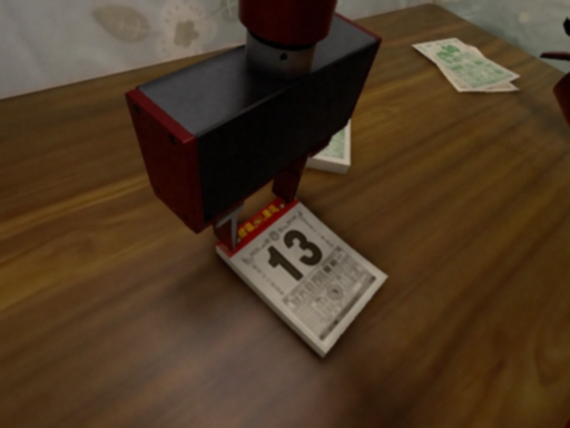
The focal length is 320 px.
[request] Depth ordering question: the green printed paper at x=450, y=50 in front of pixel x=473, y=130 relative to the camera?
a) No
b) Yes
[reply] a
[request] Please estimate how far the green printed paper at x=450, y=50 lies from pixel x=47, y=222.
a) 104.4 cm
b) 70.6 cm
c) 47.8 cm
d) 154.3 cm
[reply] b
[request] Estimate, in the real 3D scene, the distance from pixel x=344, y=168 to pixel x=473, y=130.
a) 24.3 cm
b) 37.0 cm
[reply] a
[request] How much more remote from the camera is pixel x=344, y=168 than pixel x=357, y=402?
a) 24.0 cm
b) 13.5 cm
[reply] b
